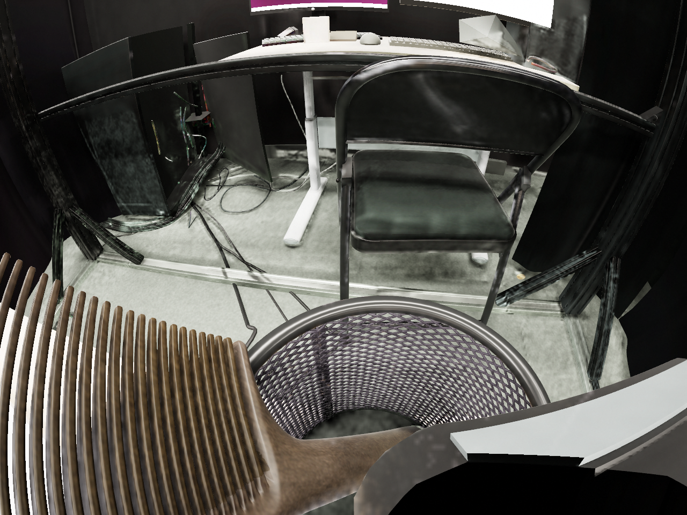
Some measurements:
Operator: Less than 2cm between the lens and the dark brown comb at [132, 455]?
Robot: no
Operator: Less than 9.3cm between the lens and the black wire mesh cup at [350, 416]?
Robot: no
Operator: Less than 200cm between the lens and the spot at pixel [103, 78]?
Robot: yes
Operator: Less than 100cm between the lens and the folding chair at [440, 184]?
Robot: yes
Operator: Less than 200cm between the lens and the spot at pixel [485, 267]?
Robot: yes
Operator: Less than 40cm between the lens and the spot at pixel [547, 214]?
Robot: no
